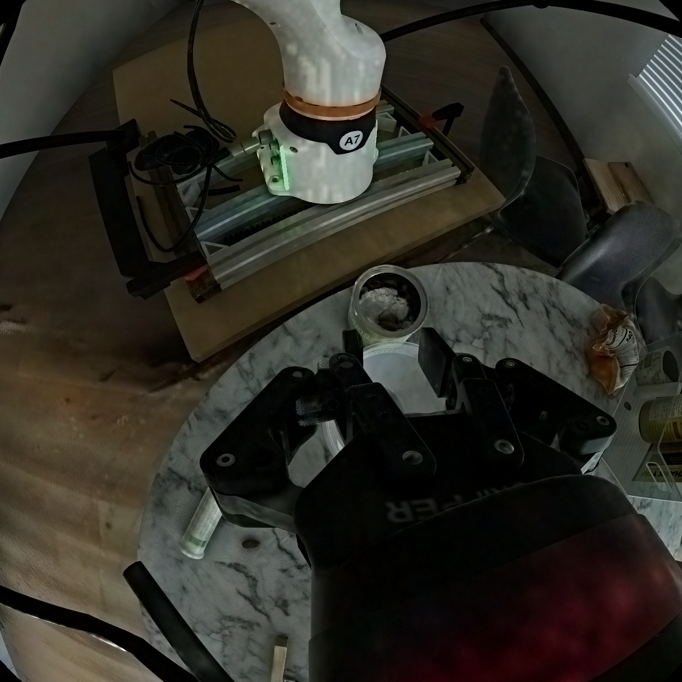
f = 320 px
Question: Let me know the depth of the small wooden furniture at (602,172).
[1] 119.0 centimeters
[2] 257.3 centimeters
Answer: [1] 119.0 centimeters

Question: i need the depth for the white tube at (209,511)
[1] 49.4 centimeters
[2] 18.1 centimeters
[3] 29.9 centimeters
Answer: [3] 29.9 centimeters

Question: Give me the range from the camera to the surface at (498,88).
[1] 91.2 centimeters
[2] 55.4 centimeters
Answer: [2] 55.4 centimeters

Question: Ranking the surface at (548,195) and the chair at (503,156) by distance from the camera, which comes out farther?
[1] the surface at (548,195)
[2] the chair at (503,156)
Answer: [1] the surface at (548,195)

